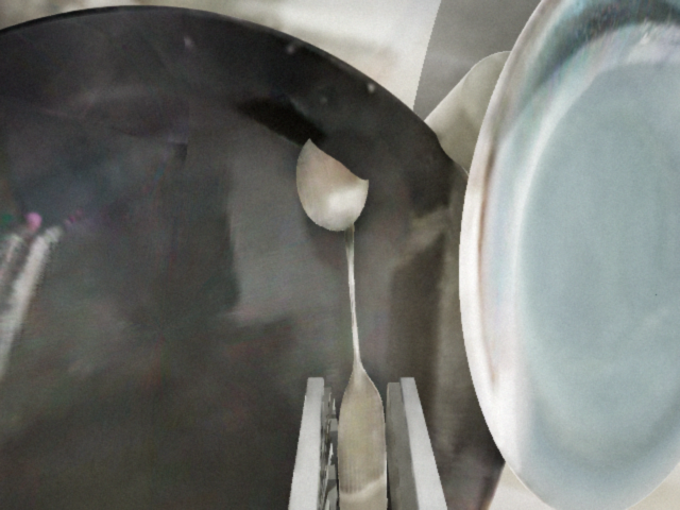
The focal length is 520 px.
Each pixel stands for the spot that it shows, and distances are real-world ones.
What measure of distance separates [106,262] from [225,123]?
78 mm

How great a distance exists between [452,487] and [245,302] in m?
0.098

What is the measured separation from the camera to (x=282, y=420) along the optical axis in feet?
0.608

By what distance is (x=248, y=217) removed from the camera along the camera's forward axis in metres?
0.216

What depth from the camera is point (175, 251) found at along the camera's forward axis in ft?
0.681

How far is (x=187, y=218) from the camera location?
0.214 meters

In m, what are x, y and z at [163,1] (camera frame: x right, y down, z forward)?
(-0.082, -0.118, 0.241)

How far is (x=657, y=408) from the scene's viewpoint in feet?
0.635

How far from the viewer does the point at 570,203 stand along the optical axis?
16.9cm

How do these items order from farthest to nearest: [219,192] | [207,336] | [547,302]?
[219,192] > [207,336] > [547,302]

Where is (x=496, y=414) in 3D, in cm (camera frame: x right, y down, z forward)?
(3.9, 4.0, 12.9)

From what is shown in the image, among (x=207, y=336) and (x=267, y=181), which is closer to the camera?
(x=207, y=336)

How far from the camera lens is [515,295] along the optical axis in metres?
0.137

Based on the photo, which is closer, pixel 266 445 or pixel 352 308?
pixel 266 445

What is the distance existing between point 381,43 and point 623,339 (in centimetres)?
16.3

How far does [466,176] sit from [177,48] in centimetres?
13.0

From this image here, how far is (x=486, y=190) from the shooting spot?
0.120 metres
